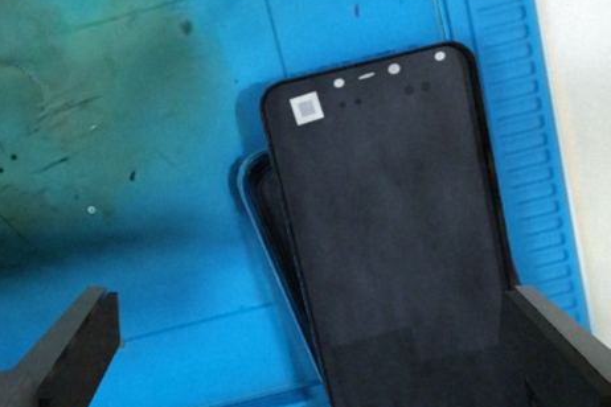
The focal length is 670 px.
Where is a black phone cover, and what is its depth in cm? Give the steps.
Location: (363, 243)
Endpoints: (304, 299), (510, 250)
Size in the image = sqrt((510 - 304)**2 + (299 - 250)**2) = 212 px
True size ~ 7.7 cm
Distance from the camera = focal length * true size / size in the image = 670 * 7.7 / 212 = 24.3 cm
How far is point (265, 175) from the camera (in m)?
0.25
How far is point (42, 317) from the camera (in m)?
0.26
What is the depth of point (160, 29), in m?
0.24
